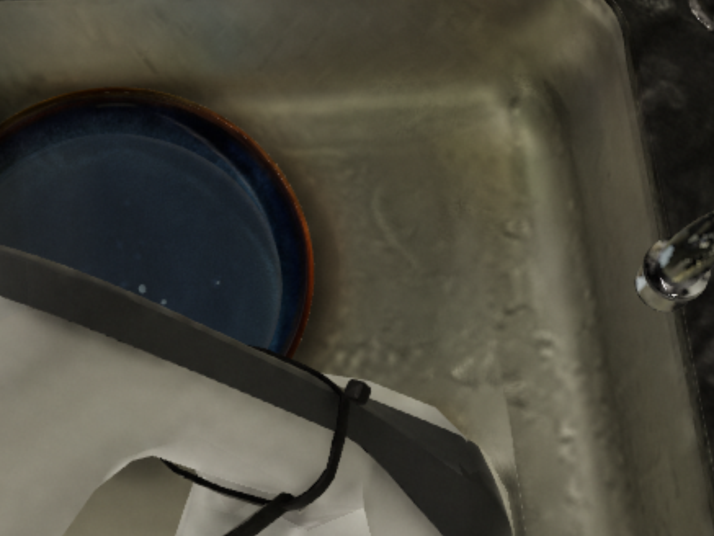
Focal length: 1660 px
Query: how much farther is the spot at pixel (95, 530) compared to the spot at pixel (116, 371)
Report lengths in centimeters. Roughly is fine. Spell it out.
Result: fifty-three centimetres
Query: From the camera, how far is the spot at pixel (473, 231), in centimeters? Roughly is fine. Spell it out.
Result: ninety-nine centimetres
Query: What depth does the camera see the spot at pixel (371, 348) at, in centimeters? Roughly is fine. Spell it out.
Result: ninety-six centimetres
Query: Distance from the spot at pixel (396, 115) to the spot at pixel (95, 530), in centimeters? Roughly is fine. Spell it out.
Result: thirty-one centimetres
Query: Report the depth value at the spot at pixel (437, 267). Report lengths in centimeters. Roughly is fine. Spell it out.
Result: ninety-eight centimetres
